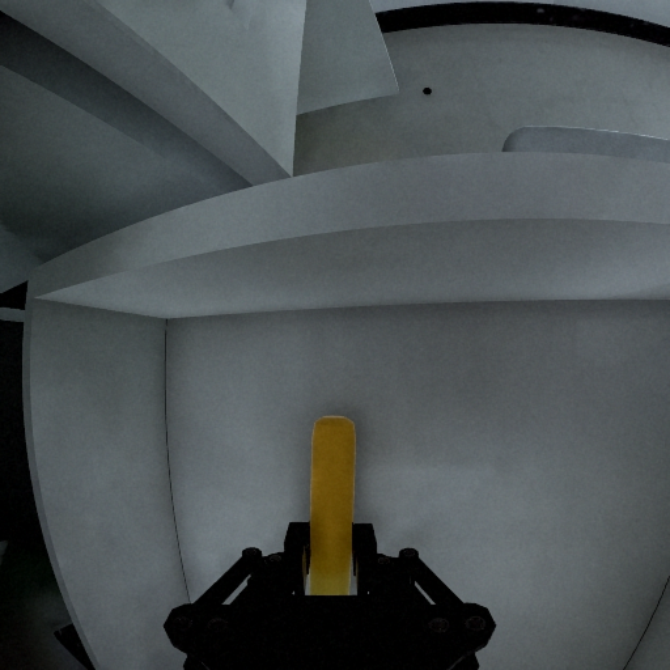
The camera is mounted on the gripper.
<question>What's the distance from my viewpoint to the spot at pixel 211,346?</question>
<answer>17.6 cm</answer>
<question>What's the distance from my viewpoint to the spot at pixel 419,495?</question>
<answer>13.5 cm</answer>
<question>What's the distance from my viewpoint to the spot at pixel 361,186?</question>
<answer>6.1 cm</answer>
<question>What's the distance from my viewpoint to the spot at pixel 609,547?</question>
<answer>10.1 cm</answer>
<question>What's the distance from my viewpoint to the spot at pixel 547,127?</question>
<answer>36.9 cm</answer>
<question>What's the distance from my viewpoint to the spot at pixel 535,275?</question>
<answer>8.7 cm</answer>
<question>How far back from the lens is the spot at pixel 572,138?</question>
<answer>35.4 cm</answer>
